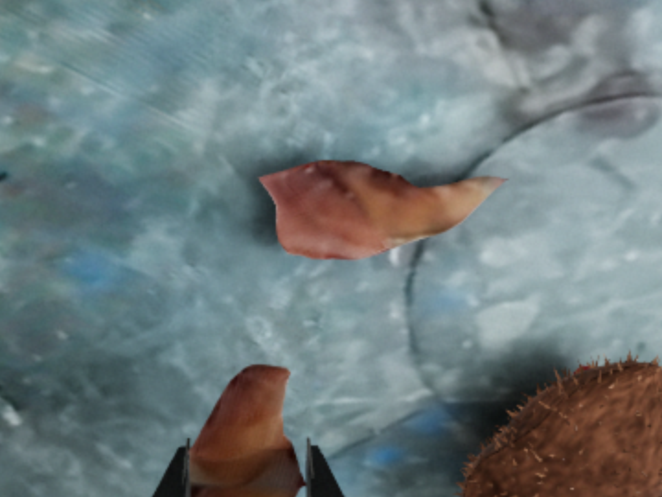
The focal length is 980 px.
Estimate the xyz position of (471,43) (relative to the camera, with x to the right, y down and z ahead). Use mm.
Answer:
(21, -30, 149)

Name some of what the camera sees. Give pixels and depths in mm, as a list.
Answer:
- curved flake [230,492]: 143 mm

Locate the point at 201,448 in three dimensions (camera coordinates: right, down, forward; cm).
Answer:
(-1.8, 2.8, 13.5)

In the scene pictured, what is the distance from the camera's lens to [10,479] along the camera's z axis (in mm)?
172

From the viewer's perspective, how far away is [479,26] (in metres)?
0.148

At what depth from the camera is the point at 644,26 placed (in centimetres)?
15.1

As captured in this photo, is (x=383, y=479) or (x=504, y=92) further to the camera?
(x=383, y=479)

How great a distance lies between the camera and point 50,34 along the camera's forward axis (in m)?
0.143

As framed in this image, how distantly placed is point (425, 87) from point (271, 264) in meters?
0.037

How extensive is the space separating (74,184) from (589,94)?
0.263ft

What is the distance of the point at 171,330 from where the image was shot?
163 mm

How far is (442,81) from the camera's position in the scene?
0.151m

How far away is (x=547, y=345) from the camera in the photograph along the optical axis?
0.559 ft

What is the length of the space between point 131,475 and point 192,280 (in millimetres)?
41

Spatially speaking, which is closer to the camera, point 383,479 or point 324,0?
point 324,0

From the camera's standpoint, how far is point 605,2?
14.9 centimetres

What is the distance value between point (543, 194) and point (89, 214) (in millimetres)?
72
